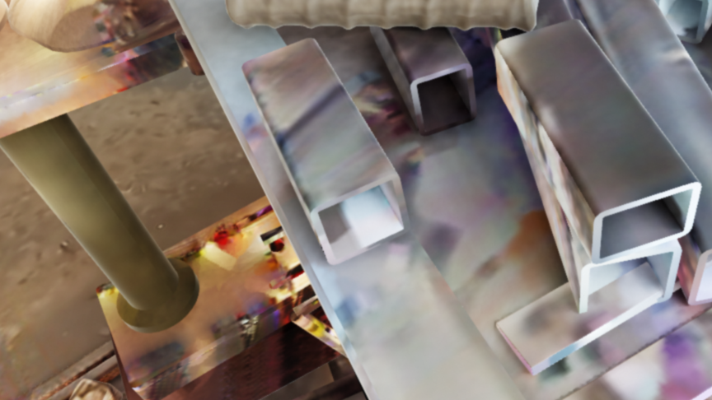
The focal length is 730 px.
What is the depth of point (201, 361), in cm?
81.4
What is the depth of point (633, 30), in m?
0.222
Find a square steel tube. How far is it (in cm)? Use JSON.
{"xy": [589, 155], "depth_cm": 16.5}
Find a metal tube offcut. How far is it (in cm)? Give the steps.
Pixel: (340, 160)
Opposite edges: (283, 167), (369, 127)
Apparent span = √((369 - 283)² + (167 - 127)²) = 95 px
True span ≈ 2.4 cm
Depth = focal length × true span / apparent span = 730 × 2.4 / 95 = 18.4 cm
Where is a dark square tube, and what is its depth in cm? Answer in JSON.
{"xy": [429, 78], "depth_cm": 22.1}
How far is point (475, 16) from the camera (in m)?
0.220
